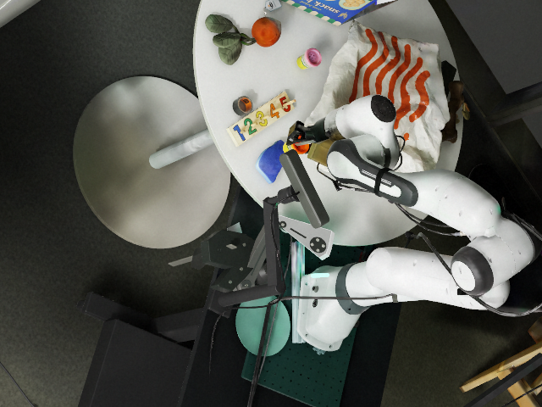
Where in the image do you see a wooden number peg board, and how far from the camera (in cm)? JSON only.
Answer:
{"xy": [276, 112], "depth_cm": 304.8}

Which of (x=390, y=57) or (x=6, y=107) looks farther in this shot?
(x=6, y=107)

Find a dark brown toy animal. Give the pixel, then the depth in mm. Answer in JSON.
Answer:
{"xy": [452, 86], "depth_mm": 3373}

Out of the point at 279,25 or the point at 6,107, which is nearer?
the point at 279,25

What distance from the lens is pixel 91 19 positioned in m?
4.04

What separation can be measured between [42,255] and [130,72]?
74.1cm

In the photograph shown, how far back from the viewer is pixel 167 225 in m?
4.04

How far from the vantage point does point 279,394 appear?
299.1cm

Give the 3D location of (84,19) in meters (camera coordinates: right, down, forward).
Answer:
(-0.641, -0.632, 4.027)

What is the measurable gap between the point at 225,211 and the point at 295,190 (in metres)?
1.74

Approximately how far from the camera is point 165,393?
3.65 metres

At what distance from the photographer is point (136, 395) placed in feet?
11.78

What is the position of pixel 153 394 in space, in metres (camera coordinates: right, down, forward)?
(-0.362, 0.590, 3.622)

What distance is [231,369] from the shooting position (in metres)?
2.93

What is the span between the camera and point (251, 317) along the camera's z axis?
297.0 cm

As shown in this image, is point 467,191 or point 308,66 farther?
point 308,66

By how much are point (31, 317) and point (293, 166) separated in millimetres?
1550

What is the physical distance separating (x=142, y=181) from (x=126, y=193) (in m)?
0.08

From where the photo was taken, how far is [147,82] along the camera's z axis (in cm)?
410.2
